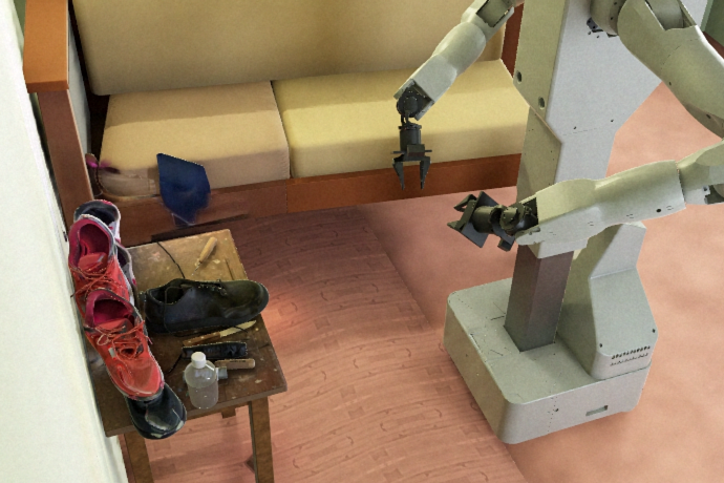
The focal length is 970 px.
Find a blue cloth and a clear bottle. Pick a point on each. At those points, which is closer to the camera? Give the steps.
Blue cloth: at (176, 173), depth ~ 295.0 cm
Clear bottle: at (200, 385), depth ~ 207.4 cm
Depths: 207.4 < 295.0
Closer to the camera: clear bottle
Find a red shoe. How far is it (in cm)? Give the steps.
Position in the image: (122, 340)
Edges: (100, 357), (143, 333)
Size in pixels = sqrt((143 - 100)**2 + (357 - 333)**2) = 49 px
Real size ~ 10.1 cm
Distance = focal length * real size / size in pixels = 970 * 10.1 / 49 = 199.9 cm
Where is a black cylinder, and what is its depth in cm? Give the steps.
Position in the image: (212, 352)
Edges: (181, 351), (246, 349)
Size in pixels = sqrt((246 - 181)**2 + (351 - 349)**2) = 65 px
Real size ~ 14.7 cm
Distance = focal length * real size / size in pixels = 970 * 14.7 / 65 = 219.4 cm
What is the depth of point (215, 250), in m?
2.52
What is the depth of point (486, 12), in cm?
267.7
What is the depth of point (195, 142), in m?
3.06
